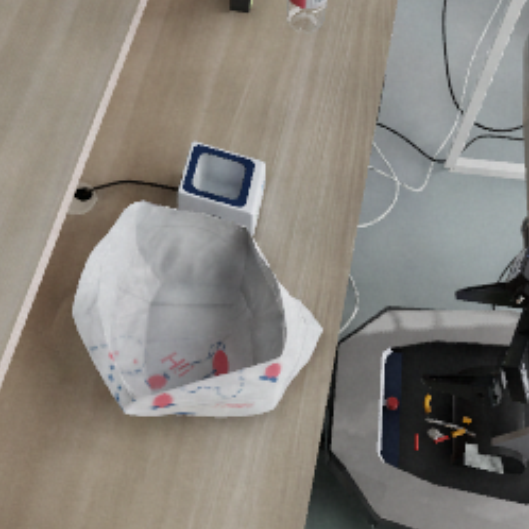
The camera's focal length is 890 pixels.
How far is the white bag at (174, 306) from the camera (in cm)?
115.6
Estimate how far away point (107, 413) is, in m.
1.107
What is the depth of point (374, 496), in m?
1.598
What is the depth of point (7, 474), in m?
1.061
